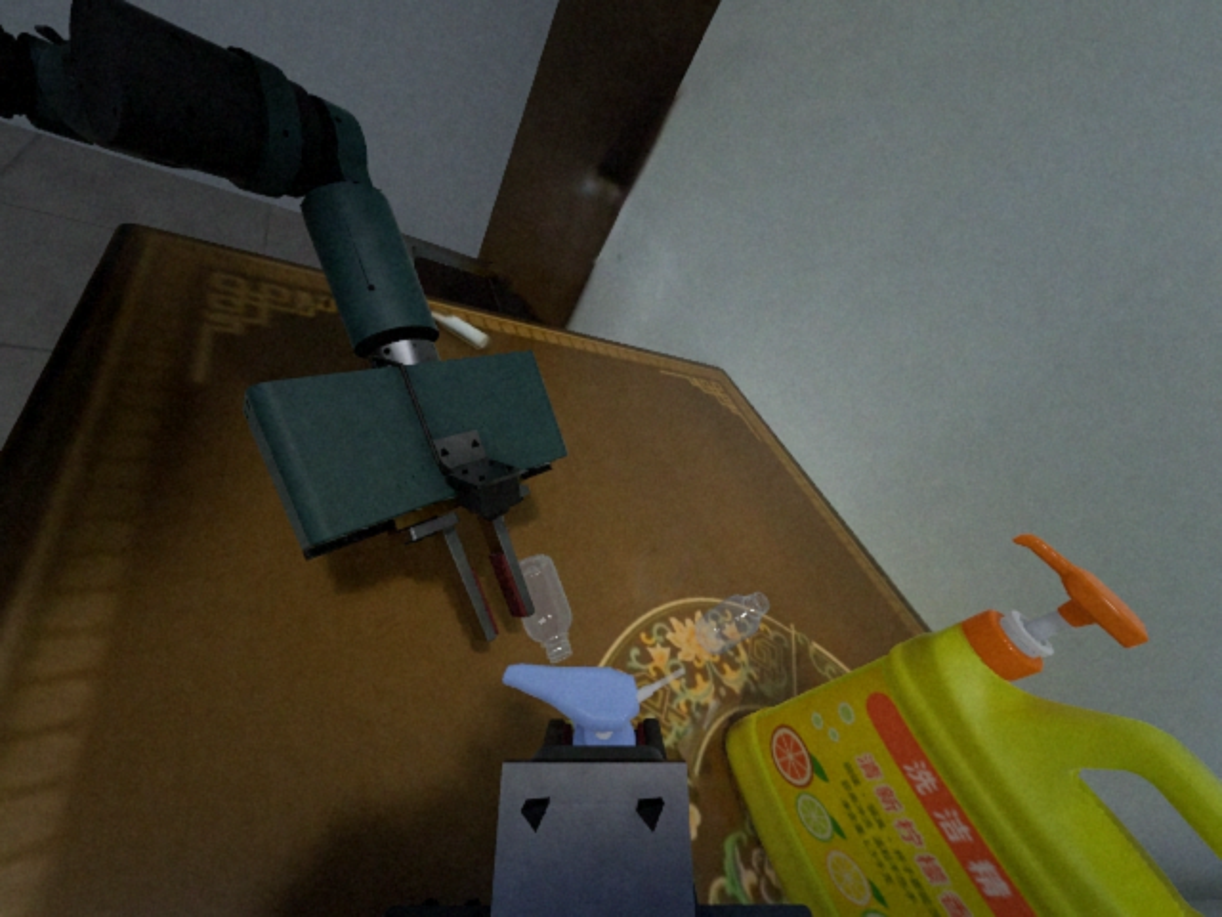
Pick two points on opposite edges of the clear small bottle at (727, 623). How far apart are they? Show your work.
Actual span ≈ 7.4 cm
Opposite edges: (699, 643), (767, 598)
Span in pixels = sqrt((767 - 699)^2 + (643 - 598)^2) = 82 px
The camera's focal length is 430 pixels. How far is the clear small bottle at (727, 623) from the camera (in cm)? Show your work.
Distance = focal length * actual span / span in pixels = 430 * 7.4 / 82 = 38.8 cm
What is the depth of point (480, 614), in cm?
23.8
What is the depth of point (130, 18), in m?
0.17
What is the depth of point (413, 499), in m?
0.22
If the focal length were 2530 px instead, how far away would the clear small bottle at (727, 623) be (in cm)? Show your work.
Distance = focal length * actual span / span in pixels = 2530 * 7.4 / 82 = 228.3 cm
